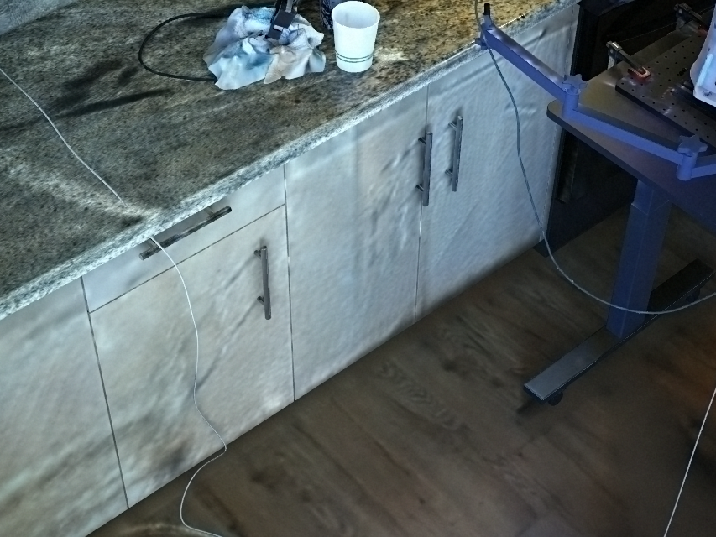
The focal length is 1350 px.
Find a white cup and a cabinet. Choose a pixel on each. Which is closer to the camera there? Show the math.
White cup: pixel (349, 53), depth ~ 248.8 cm
Cabinet: pixel (363, 300), depth ~ 290.7 cm
Comparison: 248.8 < 290.7
Answer: white cup
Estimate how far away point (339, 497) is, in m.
2.894
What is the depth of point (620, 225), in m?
3.480
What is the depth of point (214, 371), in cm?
268.4
